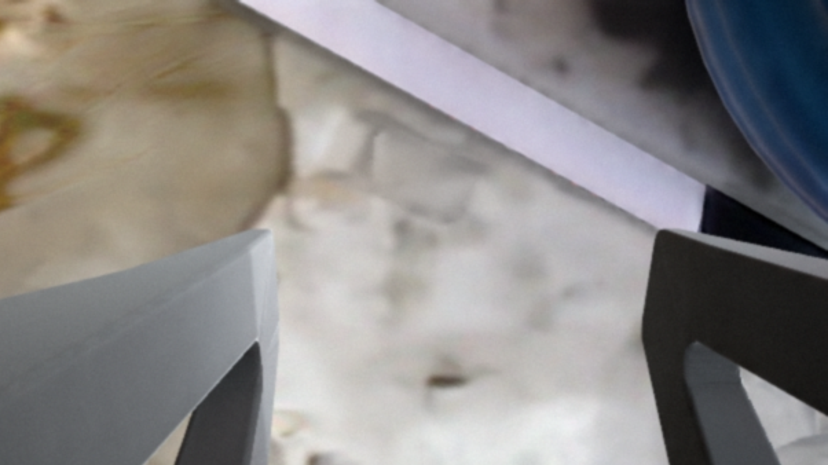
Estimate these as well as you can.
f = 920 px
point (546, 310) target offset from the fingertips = 3.5 centimetres right, 8.0 centimetres down, 12.1 centimetres forward
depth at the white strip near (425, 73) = 24.9 centimetres
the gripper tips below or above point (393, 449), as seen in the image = Above
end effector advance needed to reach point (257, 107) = 14.7 centimetres
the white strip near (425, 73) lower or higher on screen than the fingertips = Higher
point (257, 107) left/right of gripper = Left
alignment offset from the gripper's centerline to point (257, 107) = 4.4 centimetres left, 3.1 centimetres down
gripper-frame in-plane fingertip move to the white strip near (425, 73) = 0.2 centimetres right, 2.3 centimetres down
